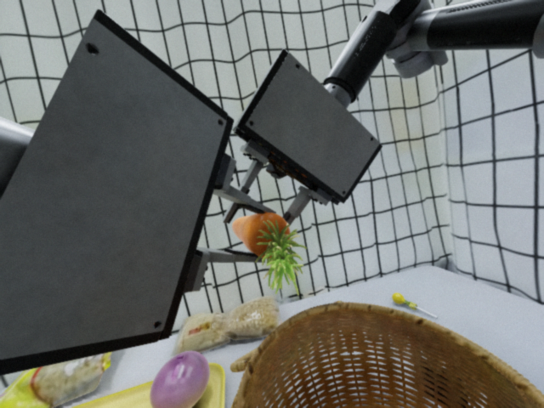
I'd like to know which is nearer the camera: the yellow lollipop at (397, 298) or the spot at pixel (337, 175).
the spot at pixel (337, 175)
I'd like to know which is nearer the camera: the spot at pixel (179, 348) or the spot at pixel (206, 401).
the spot at pixel (206, 401)
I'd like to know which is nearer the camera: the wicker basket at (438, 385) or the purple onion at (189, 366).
the wicker basket
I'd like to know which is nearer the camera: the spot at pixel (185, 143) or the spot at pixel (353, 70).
the spot at pixel (185, 143)
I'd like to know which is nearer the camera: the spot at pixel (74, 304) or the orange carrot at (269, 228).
the spot at pixel (74, 304)
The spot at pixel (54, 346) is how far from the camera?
8.5 centimeters
